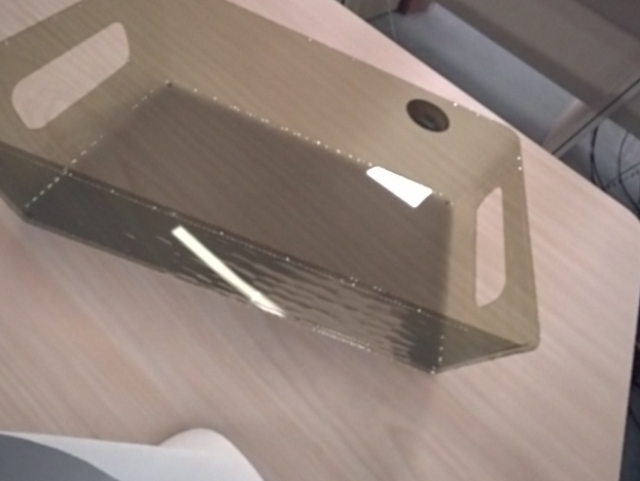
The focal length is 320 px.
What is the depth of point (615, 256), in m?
0.30
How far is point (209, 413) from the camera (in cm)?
15.5
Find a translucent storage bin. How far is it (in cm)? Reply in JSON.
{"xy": [264, 135], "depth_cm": 25.3}
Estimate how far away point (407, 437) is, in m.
0.17
